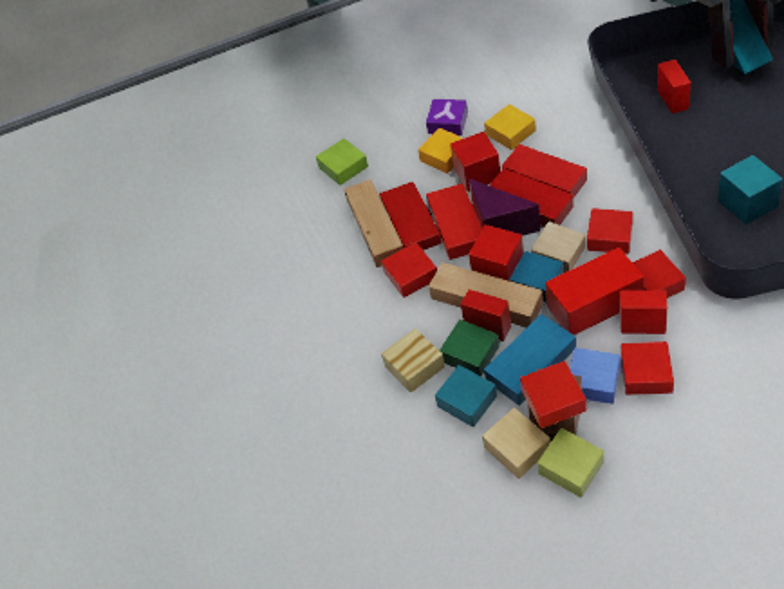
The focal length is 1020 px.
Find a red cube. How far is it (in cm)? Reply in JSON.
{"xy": [499, 243], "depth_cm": 70.8}
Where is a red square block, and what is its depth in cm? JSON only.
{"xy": [653, 371], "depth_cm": 63.6}
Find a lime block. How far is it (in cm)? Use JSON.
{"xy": [564, 454], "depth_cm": 60.5}
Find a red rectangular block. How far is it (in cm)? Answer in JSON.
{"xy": [560, 168], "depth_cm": 77.0}
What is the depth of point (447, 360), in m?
0.674
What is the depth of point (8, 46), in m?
2.360
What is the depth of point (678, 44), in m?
0.864
